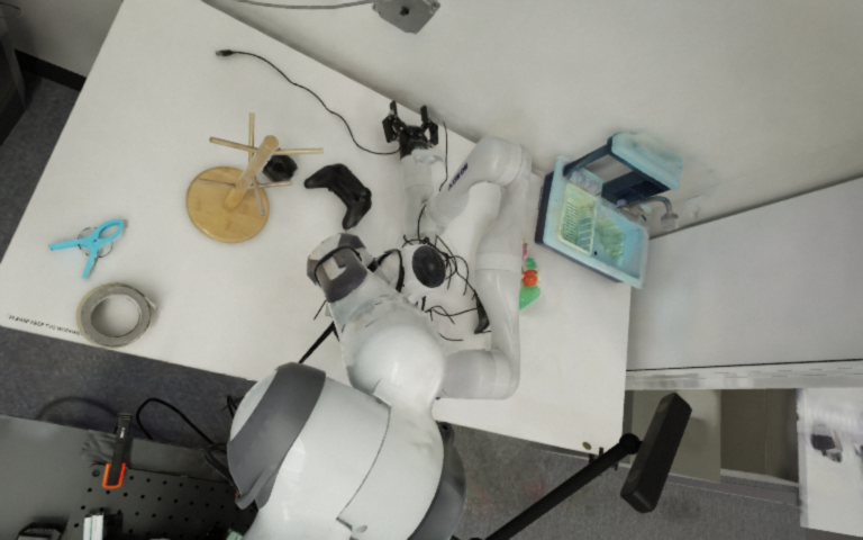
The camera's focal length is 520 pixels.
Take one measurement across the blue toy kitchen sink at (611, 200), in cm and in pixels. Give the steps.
True size ≈ 38.9 cm
Edges: (579, 265), (645, 134)
Size in the image = √((645 - 579)² + (265 - 134)²) = 147 px
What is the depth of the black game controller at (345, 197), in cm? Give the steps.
True size ≈ 14.3 cm
Edges: (319, 170), (363, 216)
Size in the image = √((363 - 319)² + (216 - 170)²) = 64 px
Depth = focal length × true size / size in the image = 520 × 14.3 / 64 = 116.2 cm
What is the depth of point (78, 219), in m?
0.951
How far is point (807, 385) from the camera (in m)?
1.236
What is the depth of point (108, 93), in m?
1.015
